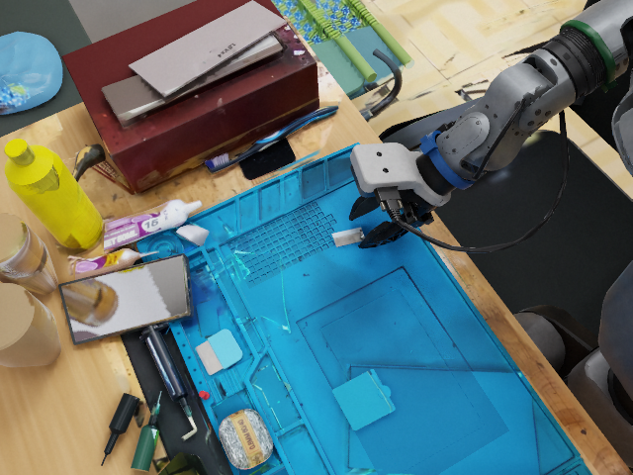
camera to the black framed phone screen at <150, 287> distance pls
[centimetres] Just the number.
64.9

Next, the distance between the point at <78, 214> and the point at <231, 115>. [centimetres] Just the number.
20.7

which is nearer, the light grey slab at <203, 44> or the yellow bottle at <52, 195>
yellow bottle

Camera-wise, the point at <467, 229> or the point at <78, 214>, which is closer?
point at <78, 214>

